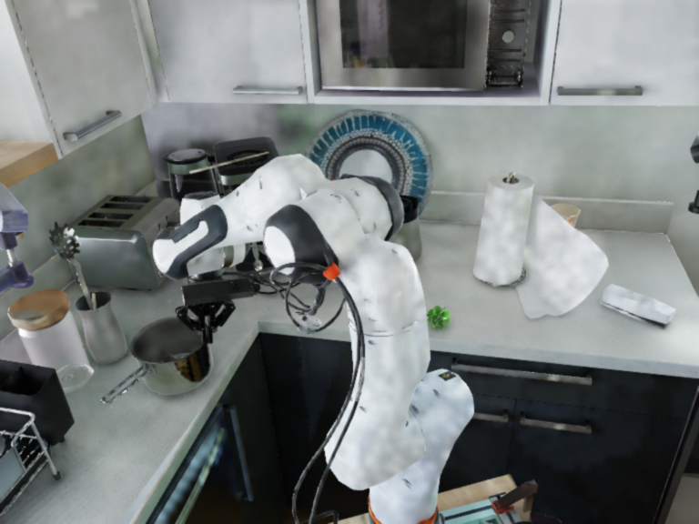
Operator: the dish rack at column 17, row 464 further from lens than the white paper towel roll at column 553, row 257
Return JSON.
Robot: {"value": false}
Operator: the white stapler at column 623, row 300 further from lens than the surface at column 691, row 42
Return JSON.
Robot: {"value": true}
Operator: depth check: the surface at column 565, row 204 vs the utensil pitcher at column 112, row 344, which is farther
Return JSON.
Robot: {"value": "surface at column 565, row 204"}
